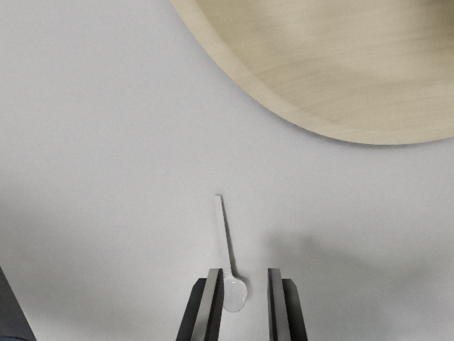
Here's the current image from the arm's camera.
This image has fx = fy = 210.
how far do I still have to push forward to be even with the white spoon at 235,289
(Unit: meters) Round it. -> About 0.09 m
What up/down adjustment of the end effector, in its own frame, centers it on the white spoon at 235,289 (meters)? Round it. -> 0.12 m down
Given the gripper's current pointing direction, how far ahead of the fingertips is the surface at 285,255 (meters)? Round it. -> About 0.08 m
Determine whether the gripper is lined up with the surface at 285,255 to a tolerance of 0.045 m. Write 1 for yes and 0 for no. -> 0
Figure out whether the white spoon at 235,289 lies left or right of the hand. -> Left
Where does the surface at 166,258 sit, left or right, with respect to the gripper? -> Left
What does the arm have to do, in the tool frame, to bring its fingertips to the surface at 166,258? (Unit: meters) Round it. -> 0.09 m left, 0.07 m down, 0.08 m forward
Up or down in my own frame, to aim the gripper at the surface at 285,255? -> Down
